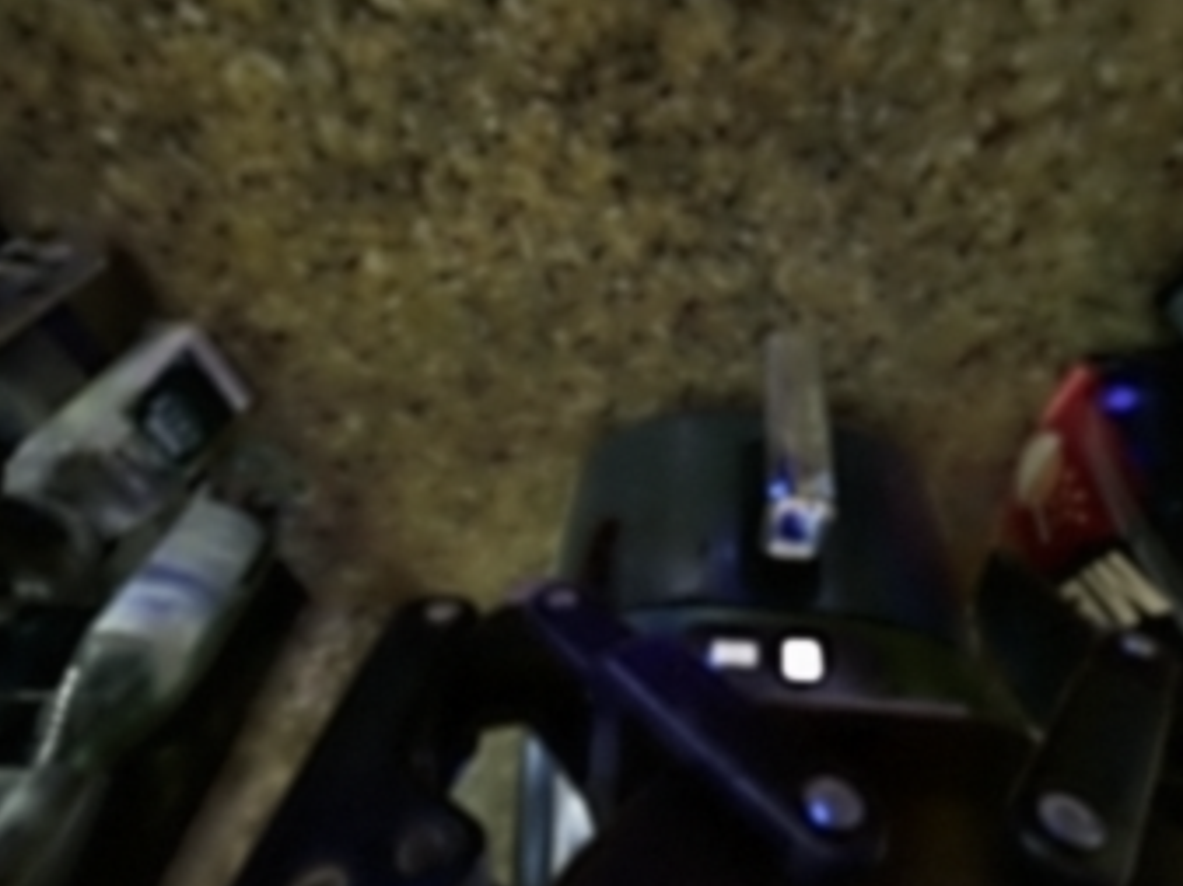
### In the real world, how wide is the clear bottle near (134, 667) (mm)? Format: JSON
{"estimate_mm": 69}

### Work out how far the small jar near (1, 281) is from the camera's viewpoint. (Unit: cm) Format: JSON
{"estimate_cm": 35.1}

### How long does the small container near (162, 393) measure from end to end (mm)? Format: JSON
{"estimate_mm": 132}

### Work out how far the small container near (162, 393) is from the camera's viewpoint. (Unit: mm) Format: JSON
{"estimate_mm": 415}

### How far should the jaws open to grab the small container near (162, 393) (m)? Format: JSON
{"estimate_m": 0.084}

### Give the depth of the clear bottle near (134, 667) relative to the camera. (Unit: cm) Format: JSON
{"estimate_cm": 39.1}

